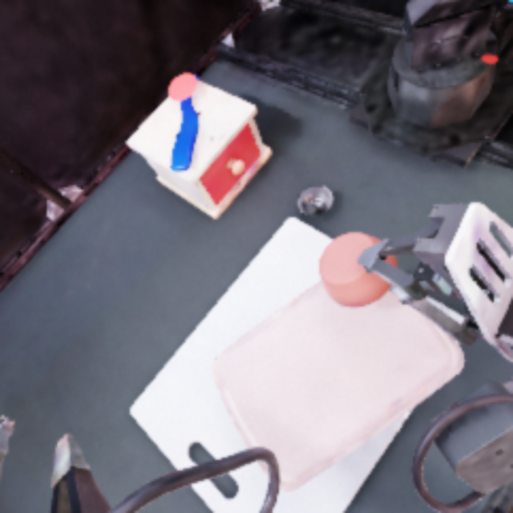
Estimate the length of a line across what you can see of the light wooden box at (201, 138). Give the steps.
True size ≈ 18.3 cm
Endpoints: (161, 104), (250, 180)
Size in pixels = √((250 − 161)² + (180 − 104)²) = 117 px
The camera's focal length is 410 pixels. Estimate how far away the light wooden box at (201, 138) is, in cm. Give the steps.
Depth = focal length × true size / size in pixels = 410 × 18.3 / 117 = 64.1 cm
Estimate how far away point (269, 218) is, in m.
0.626
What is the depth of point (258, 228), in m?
0.623
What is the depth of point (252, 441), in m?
0.384
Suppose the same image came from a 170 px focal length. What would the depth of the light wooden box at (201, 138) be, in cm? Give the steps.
Depth = focal length × true size / size in pixels = 170 × 18.3 / 117 = 26.6 cm
